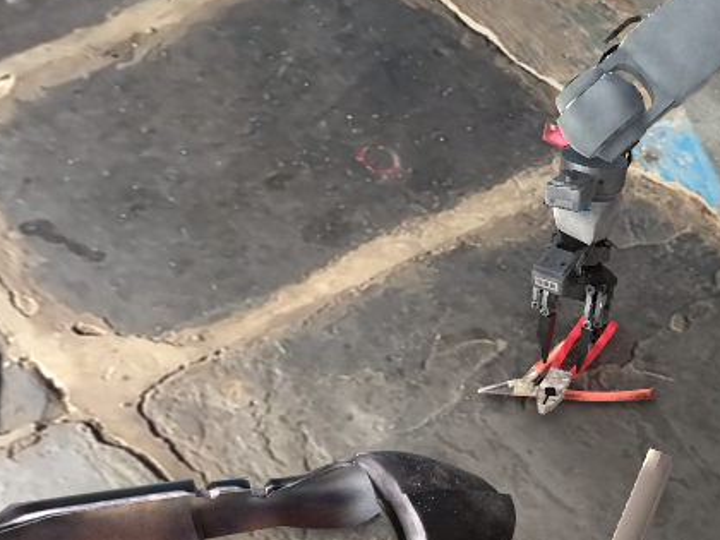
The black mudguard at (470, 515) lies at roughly 9.3ft from the camera.
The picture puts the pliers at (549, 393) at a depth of 10.1ft.
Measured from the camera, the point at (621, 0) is 12.2ft away.
